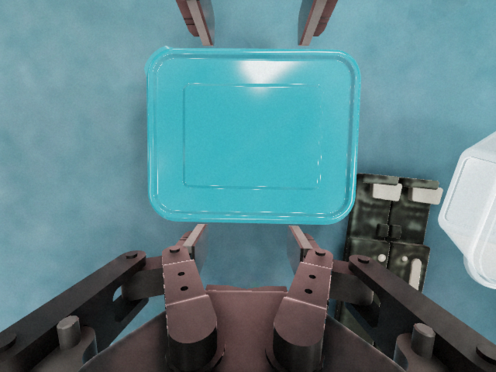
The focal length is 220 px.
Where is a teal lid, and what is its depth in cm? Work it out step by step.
Pixel: (295, 137)
Edges: (147, 133), (357, 137)
Apparent size = sqrt((357 - 147)^2 + (137 - 133)^2) = 210 px
True size ≈ 13.7 cm
Depth = focal length * true size / apparent size = 220 * 13.7 / 210 = 14.4 cm
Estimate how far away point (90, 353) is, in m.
0.065
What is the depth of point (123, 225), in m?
0.187
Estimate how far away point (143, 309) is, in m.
0.194
